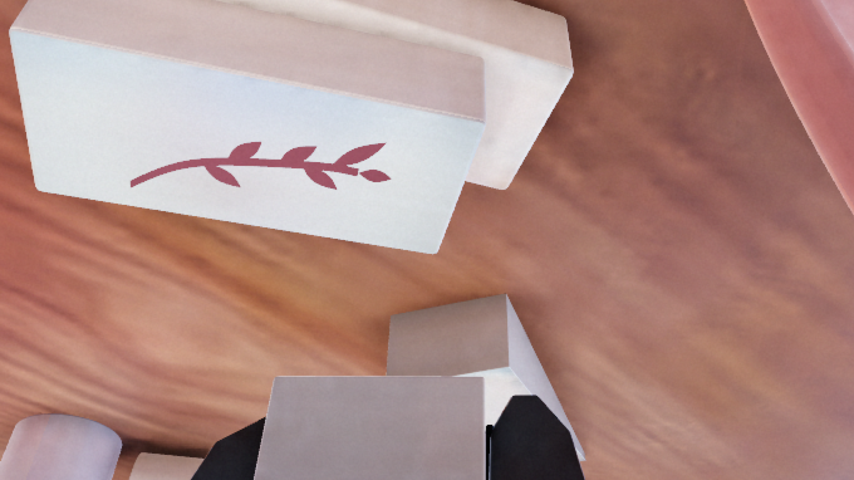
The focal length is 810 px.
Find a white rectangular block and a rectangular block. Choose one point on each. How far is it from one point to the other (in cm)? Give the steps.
White rectangular block: pixel (291, 111), depth ≈ 10.9 cm
Rectangular block: pixel (420, 9), depth ≈ 12.0 cm
Offset across the image ≈ 2.3 cm
Depth offset = 12.0 − 10.9 = 1.1 cm
Total distance = √(offset across the image² + depth offset²) = √(2.3² + 1.1²) = 2.5 cm
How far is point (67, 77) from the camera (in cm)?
10.5
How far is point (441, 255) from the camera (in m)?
0.180
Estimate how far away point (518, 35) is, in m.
0.125
